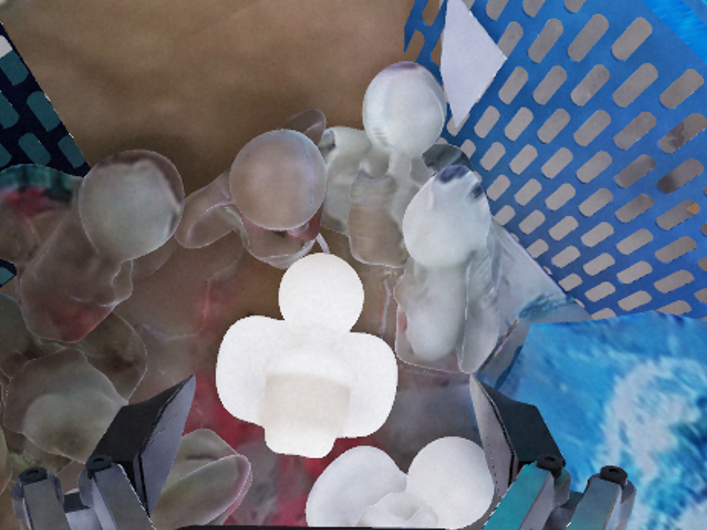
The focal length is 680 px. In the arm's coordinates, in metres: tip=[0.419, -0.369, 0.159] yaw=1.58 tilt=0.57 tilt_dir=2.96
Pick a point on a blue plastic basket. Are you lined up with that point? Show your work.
Blue plastic basket: pixel (179, 68)
Where the gripper would land: (310, 398)
Error right in the image: about -0.061 m
Error up in the image: about 0.137 m
Image right, in the arm's axes = (cos(yaw), sin(yaw)) = (cos(1.58), sin(1.58)) = (-0.009, 1.000)
Image up, in the arm's axes = (-sin(yaw), cos(yaw)) = (-1.000, -0.009)
Move = error right * image right + error up * image up = -0.061 * (-0.009, 1.000) + 0.137 * (-1.000, -0.009) = (-0.136, -0.062) m
Target = tip + move = (0.419, -0.369) + (-0.136, -0.062) = (0.283, -0.431) m
Distance to move = sqrt((-0.136)^2 + (-0.062)^2) = 0.149 m
Lined up (within 0.02 m)? 0.149 >= 0.02, so no
